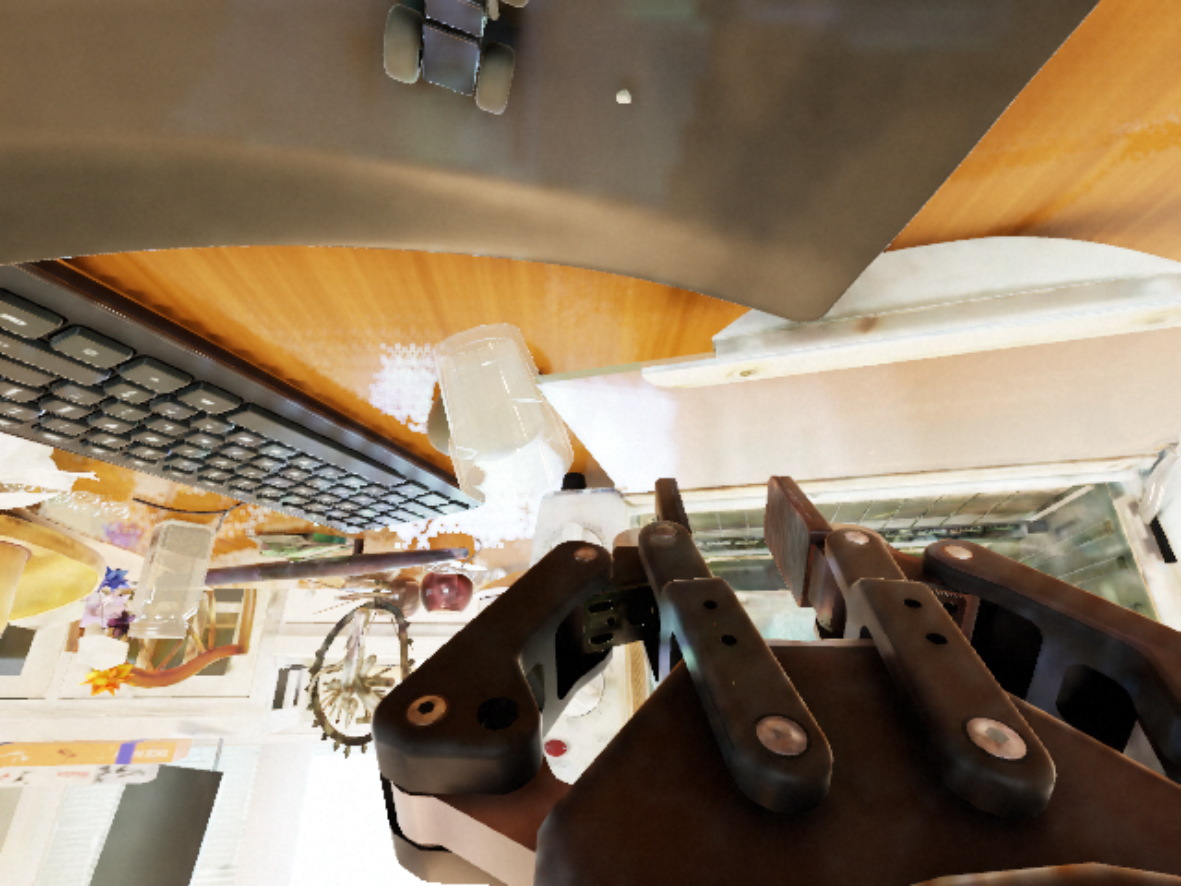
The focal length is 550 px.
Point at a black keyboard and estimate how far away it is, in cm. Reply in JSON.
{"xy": [128, 375], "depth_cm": 23.1}
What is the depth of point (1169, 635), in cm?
8.7
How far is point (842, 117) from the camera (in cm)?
12.3
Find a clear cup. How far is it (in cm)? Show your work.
Position in the image: (524, 434)
Edges: (469, 328), (526, 498)
Size in the image = √((526 - 469)² + (498 - 328)²) = 179 px
Actual size ≈ 7.3 cm
Distance = focal length · actual size / size in the image = 550 · 7.3 / 179 = 22.4 cm
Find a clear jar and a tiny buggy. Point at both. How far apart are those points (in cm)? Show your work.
Clear jar: at (181, 587), depth ≈ 50.3 cm
Tiny buggy: at (462, 32), depth ≈ 10.8 cm
Offset across the image ≈ 41.1 cm
Depth offset = 50.3 - 10.8 = 39.5 cm
Total distance = √(offset across the image² + depth offset²) = √(41.1² + 39.5²) = 57.0 cm
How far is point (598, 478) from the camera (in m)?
0.41
